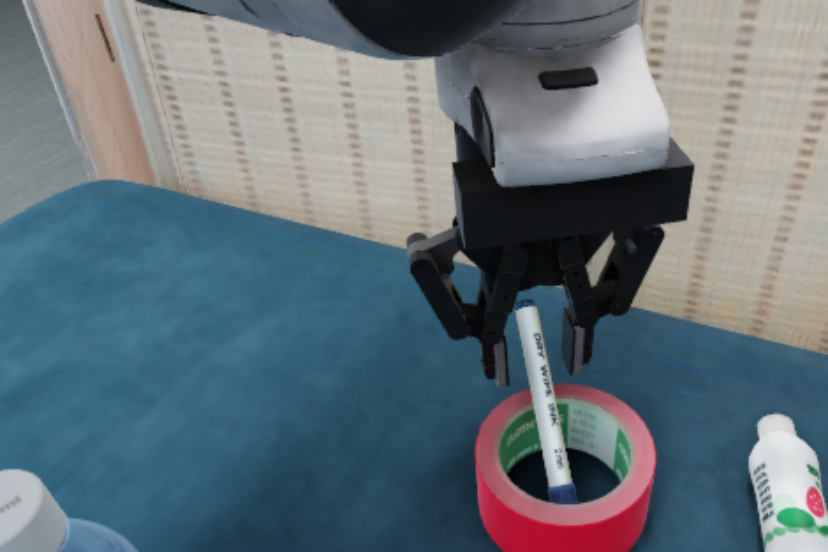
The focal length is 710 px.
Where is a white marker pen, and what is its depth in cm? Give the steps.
Position in the image: (527, 320)
Endpoints: (523, 299), (560, 484)
Span in pixels = sqrt((560 - 523)**2 + (484 - 299)**2) = 189 px
Real span ~ 11.0 cm
Depth = focal length * real span / span in pixels = 710 * 11.0 / 189 = 41.3 cm
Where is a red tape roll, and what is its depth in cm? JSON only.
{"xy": [613, 434], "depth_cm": 42.5}
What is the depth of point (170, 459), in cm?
46.1
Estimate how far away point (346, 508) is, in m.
0.428
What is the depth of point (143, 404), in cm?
49.9
